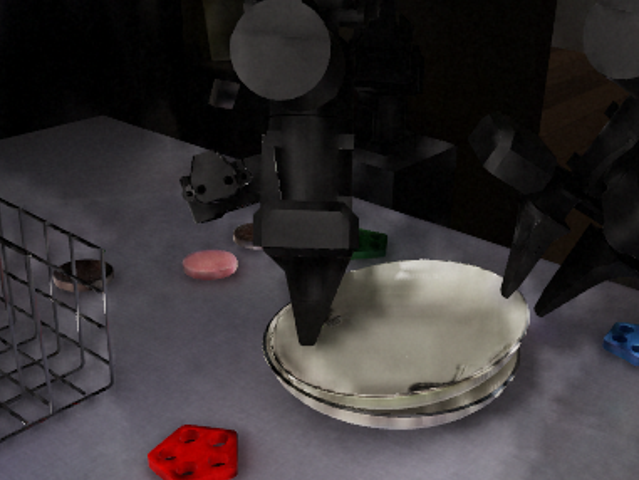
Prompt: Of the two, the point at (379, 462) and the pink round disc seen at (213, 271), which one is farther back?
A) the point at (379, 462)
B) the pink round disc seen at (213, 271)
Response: B) the pink round disc seen at (213, 271)

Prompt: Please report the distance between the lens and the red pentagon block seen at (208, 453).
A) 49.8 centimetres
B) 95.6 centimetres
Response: A) 49.8 centimetres

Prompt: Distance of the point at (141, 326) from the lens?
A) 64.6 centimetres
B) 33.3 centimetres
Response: A) 64.6 centimetres

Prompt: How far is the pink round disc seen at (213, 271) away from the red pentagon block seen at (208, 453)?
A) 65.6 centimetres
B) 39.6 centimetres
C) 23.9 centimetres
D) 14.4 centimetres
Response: C) 23.9 centimetres

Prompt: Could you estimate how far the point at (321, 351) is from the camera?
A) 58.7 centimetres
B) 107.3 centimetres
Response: A) 58.7 centimetres

